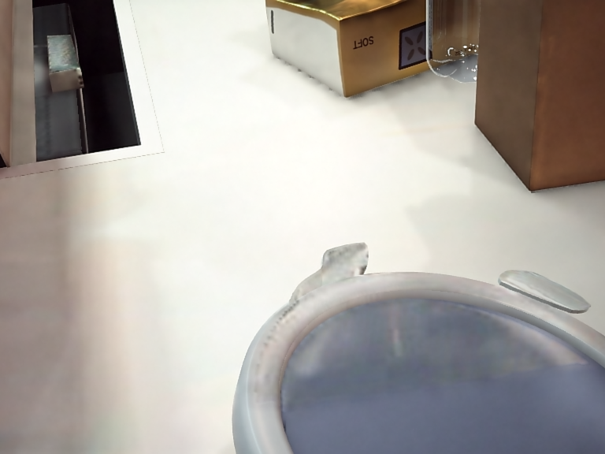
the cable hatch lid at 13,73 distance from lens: 32.7 in.
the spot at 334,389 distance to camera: 14.1 in.
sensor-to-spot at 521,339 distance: 15.9 in.
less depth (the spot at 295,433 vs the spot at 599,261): The spot at 295,433.
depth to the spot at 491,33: 25.7 in.
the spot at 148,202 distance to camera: 25.9 in.
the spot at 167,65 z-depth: 32.3 in.
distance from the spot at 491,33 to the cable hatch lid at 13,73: 14.8 in.
